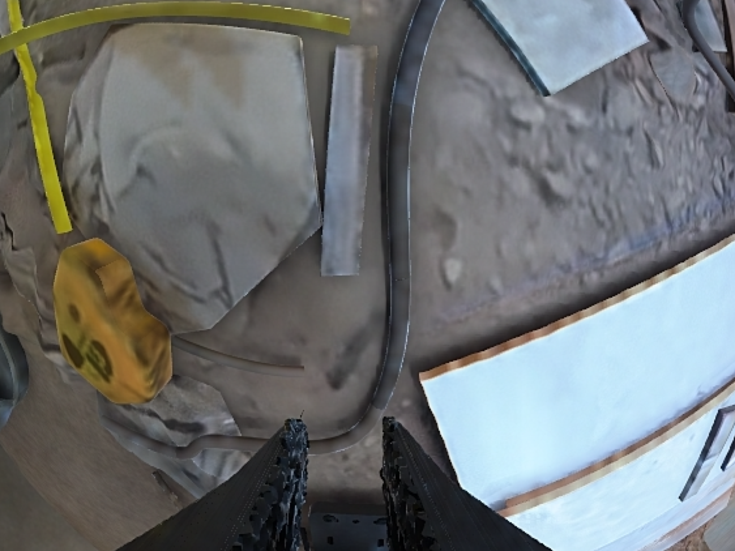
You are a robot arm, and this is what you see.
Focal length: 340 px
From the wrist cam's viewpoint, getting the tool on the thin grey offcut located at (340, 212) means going up.
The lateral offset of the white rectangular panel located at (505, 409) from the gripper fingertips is 8.8 centimetres right.
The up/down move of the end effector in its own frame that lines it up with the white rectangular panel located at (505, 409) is 5.3 centimetres down.
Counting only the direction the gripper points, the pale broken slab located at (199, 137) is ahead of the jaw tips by 8.4 centimetres.
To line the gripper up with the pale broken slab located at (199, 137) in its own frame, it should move 6.8 centimetres left and 8.8 centimetres up.
